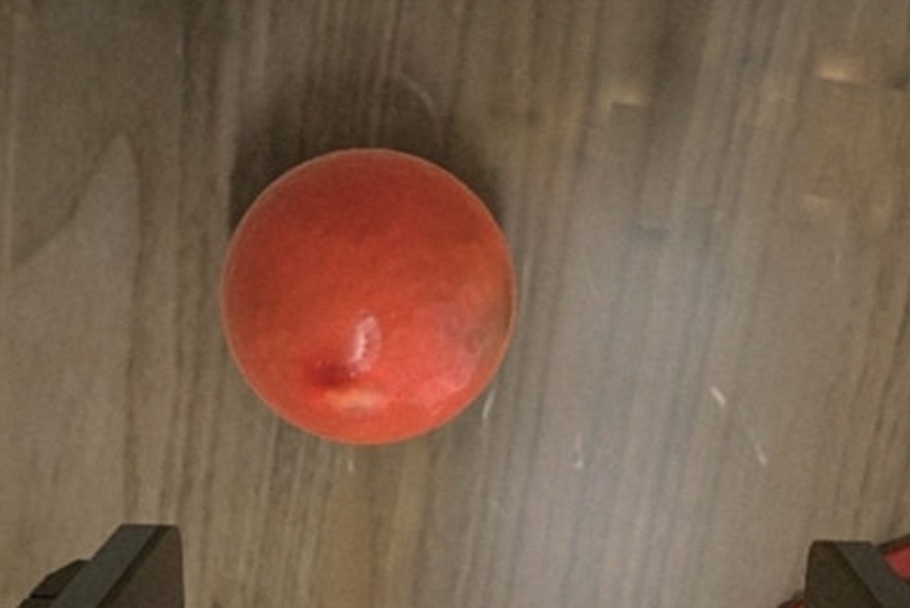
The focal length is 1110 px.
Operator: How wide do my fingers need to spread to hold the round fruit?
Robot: approx. 57 millimetres
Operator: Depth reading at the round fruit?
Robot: approx. 194 millimetres
